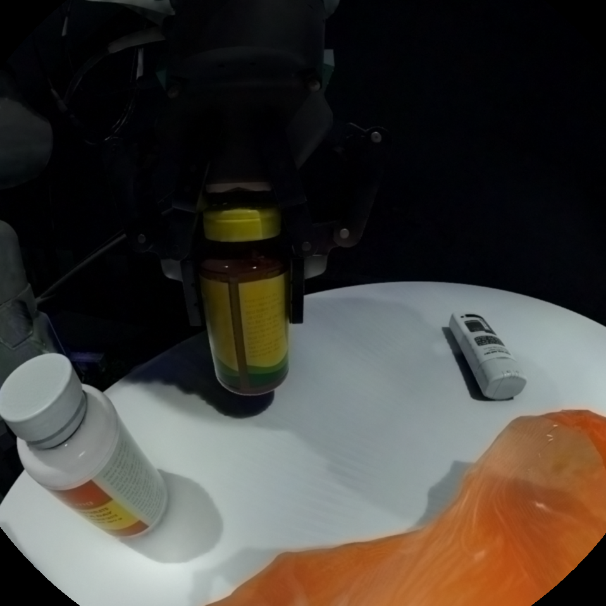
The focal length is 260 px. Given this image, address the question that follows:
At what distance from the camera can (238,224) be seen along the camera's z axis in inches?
4.31

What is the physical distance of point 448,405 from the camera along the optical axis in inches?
7.04

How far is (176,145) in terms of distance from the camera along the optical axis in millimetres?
93

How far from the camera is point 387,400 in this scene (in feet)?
0.623

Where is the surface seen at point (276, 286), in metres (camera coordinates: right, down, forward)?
(-0.013, -0.008, 0.128)

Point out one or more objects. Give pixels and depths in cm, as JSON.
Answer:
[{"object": "white bottle", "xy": [109, 478], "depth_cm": 6.6}, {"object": "yellow-lidded bottle", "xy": [235, 338], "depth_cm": 13.1}]

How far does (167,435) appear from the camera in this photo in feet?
0.492

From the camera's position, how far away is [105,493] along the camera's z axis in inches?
2.50

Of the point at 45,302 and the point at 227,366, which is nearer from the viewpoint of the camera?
the point at 227,366

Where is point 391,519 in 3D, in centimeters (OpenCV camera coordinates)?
(4.8, 11.9, 10.4)

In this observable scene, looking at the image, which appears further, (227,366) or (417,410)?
(417,410)

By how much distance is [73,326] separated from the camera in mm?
462

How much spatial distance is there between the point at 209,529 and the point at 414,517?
0.111m

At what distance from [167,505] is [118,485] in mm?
53

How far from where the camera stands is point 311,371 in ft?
0.728

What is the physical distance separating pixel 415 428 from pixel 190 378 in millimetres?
183

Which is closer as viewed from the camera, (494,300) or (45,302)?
(494,300)

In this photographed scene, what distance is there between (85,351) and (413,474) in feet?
1.746
